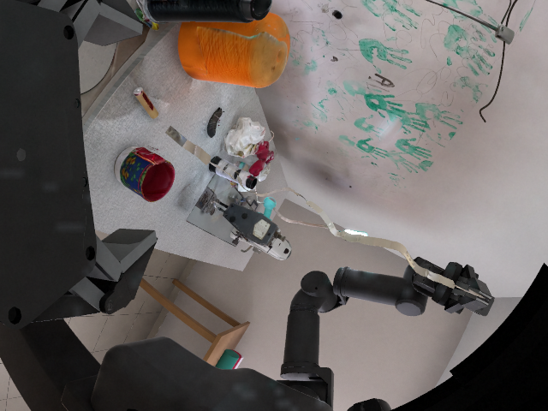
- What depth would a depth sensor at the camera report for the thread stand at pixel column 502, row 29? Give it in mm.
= 189
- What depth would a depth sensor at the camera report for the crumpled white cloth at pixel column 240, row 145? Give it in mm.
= 708
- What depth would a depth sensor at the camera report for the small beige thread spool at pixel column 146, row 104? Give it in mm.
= 415
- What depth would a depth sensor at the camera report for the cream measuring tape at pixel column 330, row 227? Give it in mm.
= 350
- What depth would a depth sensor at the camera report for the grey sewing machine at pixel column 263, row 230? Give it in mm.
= 738
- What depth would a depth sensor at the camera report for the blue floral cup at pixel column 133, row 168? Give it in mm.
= 410
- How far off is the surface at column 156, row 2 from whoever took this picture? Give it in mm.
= 284
